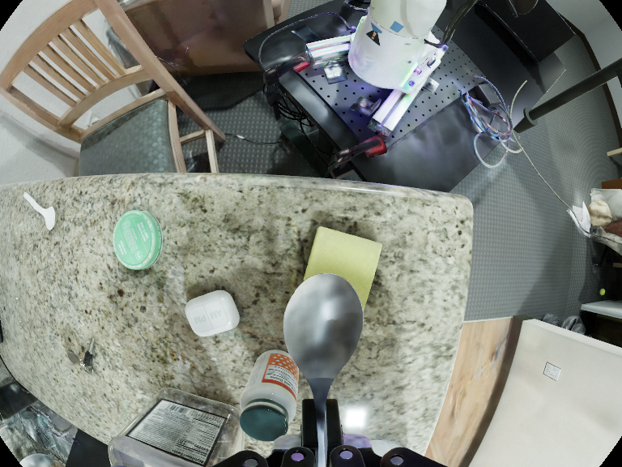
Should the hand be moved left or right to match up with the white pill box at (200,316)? left
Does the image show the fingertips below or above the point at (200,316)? below
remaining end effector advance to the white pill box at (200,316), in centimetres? ~12.9 cm
